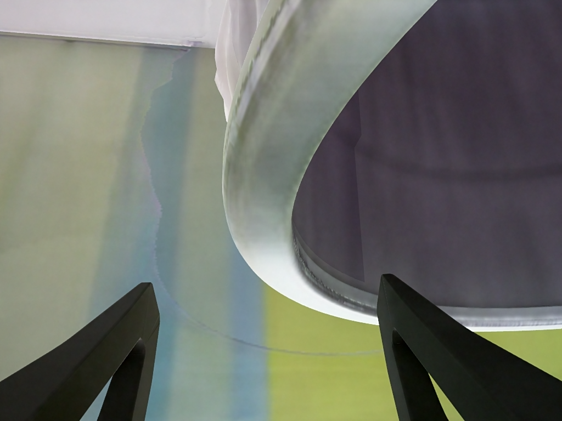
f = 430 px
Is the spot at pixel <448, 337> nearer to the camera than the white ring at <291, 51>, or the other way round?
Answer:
the white ring at <291, 51>
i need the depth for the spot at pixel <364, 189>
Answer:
20.4 cm
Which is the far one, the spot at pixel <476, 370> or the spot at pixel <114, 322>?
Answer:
the spot at pixel <114, 322>
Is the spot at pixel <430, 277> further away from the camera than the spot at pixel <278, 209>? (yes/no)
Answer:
yes
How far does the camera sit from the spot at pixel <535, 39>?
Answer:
26.4 cm
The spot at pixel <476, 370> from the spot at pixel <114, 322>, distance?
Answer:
6.9 cm
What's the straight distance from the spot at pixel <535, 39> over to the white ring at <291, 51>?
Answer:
27.7 cm
